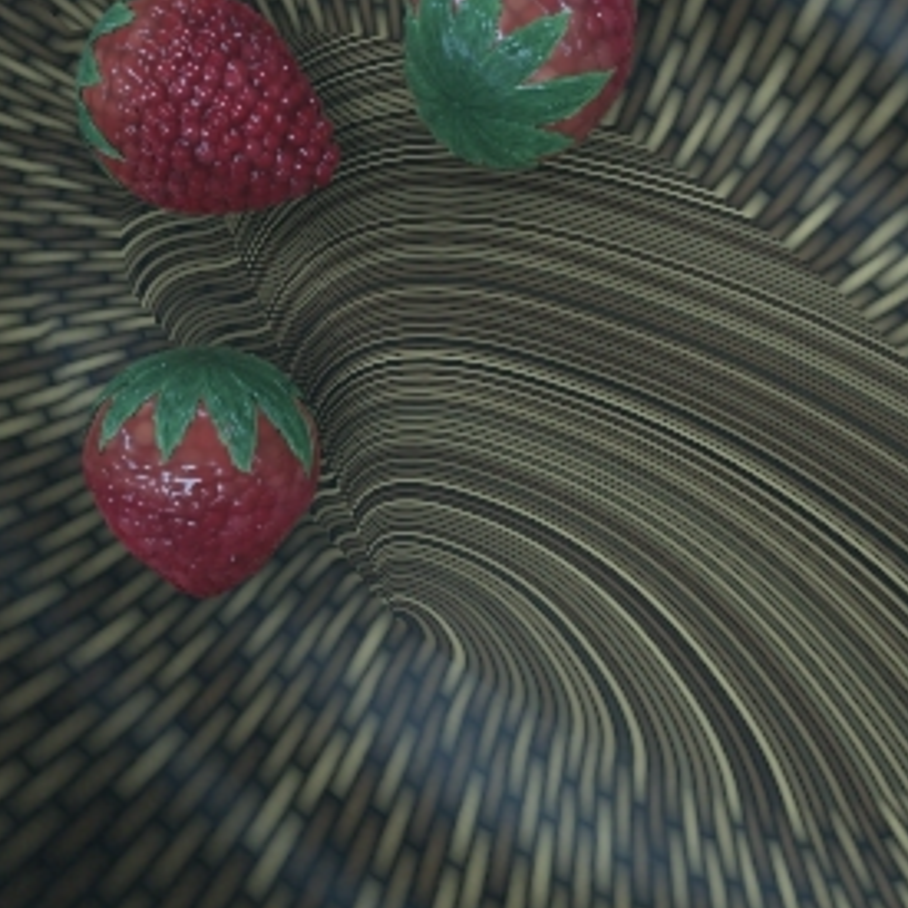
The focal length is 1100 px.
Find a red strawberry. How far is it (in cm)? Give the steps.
Location: (189, 513)
Endpoints: (120, 541), (285, 376)
Span in the image = sqrt((285 - 120)^2 + (541 - 376)^2) = 233 px
Physical span: about 3.0 cm
Depth = focal length * physical span / span in the image = 1100 * 3.0 / 233 = 14.2 cm
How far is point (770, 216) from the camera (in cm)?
16.5
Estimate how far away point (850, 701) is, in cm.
15.5
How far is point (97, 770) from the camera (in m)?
0.157
